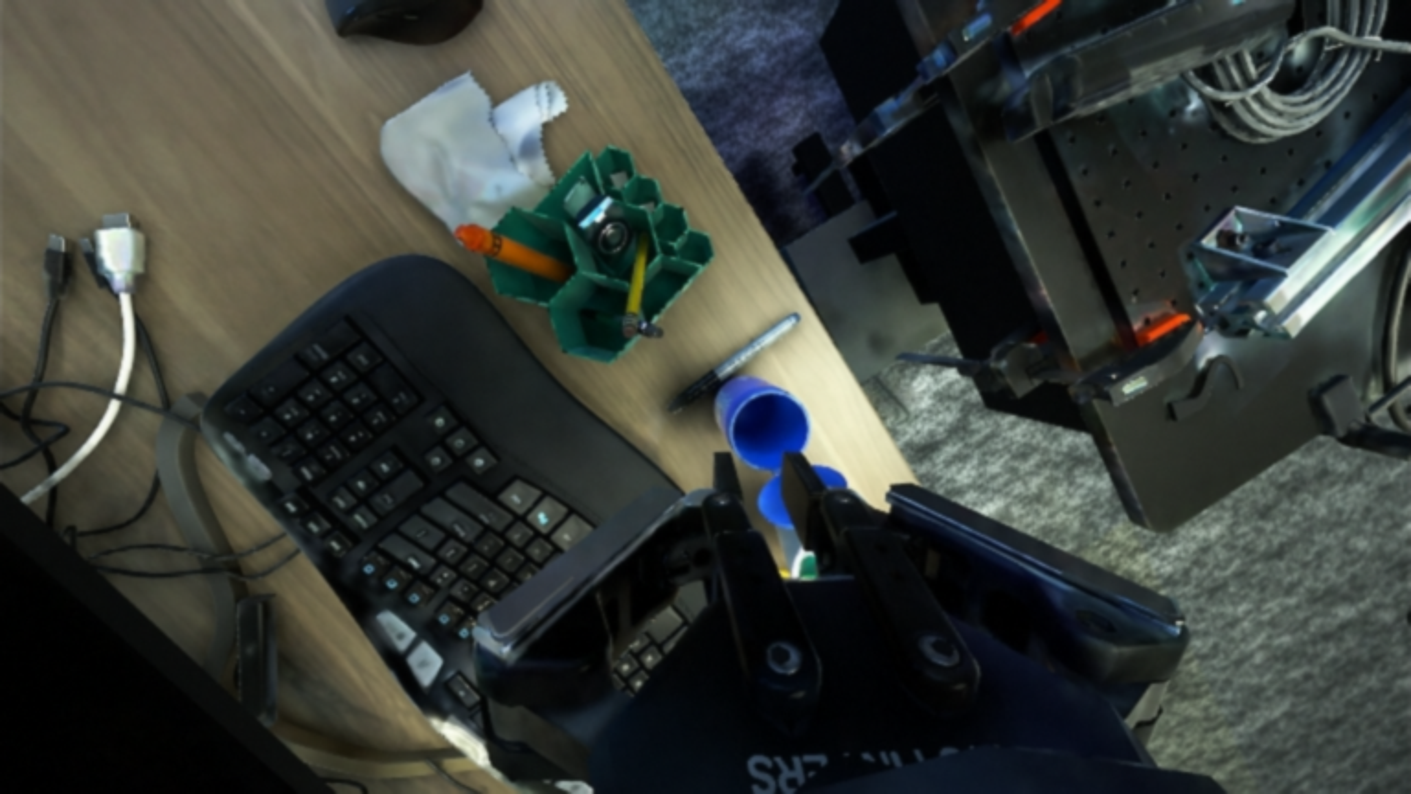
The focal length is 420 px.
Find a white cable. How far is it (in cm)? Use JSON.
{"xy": [129, 249], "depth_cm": 29.7}
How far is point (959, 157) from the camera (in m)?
0.430
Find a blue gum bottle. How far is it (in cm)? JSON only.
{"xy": [767, 419], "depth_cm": 36.8}
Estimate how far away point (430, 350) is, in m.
0.310
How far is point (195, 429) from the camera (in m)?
0.311
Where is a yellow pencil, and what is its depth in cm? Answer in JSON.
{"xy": [642, 261], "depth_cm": 28.6}
